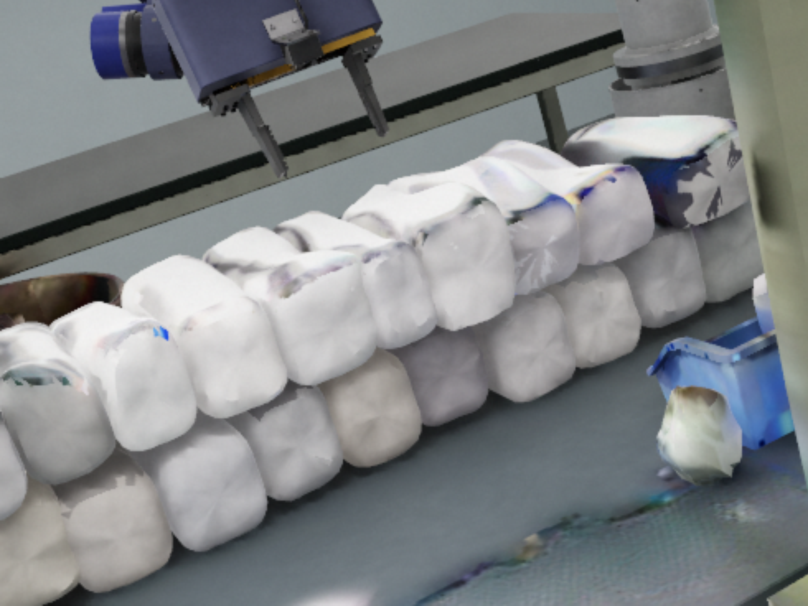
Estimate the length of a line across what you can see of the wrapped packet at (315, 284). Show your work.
Physical span ≈ 7.1 cm
Opposite edges: (268, 319), (356, 255)
Span in pixels = √((356 - 268)² + (319 - 255)²) = 109 px
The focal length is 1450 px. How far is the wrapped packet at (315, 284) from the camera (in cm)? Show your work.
Distance from the camera = focal length × physical span / span in pixels = 1450 × 7.1 / 109 = 94.4 cm
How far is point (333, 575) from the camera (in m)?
0.849
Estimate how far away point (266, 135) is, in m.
1.077
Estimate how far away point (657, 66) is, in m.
1.596
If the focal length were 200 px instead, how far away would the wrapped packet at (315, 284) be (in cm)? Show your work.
Distance from the camera = focal length × physical span / span in pixels = 200 × 7.1 / 109 = 13.0 cm
